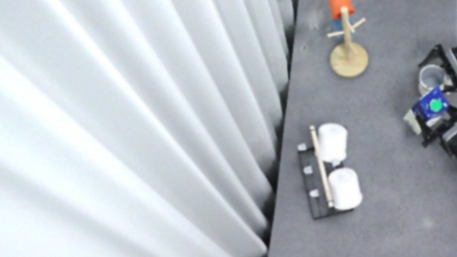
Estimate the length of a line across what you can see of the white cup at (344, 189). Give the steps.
Real size: about 12.3 cm
Edges: (339, 167), (349, 208)
Size in pixels = sqrt((349 - 339)^2 + (208 - 167)^2) = 42 px
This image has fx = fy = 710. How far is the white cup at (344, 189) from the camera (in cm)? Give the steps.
Distance = focal length * real size / size in pixels = 710 * 12.3 / 42 = 207.9 cm
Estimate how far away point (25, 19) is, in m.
0.78
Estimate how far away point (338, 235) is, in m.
2.17
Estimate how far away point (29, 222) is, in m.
0.80
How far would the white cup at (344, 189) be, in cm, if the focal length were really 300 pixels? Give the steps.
Distance = focal length * real size / size in pixels = 300 * 12.3 / 42 = 87.9 cm
